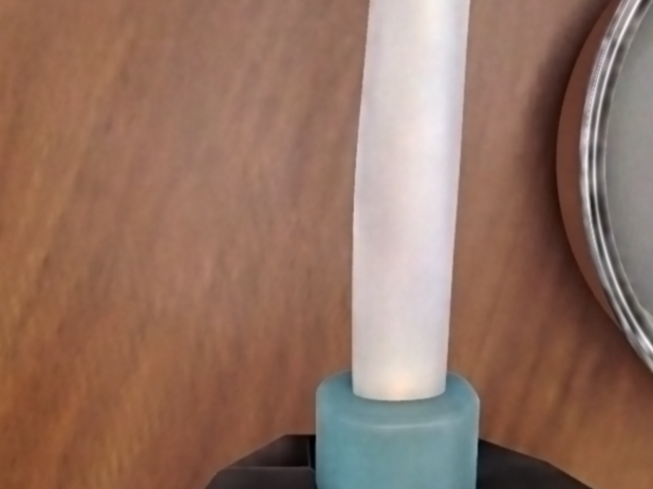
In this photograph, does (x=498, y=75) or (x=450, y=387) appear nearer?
(x=450, y=387)

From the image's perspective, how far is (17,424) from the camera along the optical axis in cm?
15.0

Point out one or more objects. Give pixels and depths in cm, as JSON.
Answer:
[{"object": "white skimmer", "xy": [378, 449], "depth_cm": 6.6}]

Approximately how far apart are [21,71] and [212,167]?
3.6 centimetres

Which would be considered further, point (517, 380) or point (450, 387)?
point (517, 380)

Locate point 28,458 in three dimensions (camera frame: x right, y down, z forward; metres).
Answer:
(-0.053, 0.038, 0.151)

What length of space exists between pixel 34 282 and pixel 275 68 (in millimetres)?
56

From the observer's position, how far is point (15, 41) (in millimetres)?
142

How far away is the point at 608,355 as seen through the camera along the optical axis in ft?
0.510

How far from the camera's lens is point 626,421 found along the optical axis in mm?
157

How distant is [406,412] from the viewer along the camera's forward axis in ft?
0.218

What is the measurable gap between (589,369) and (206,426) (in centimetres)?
6.9

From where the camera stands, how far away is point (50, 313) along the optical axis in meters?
0.148

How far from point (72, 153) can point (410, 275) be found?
3.76 inches

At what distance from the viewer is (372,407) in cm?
6.7

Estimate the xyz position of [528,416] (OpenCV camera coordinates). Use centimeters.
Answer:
(3.6, 3.1, 15.6)

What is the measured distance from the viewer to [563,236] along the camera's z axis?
0.152 meters
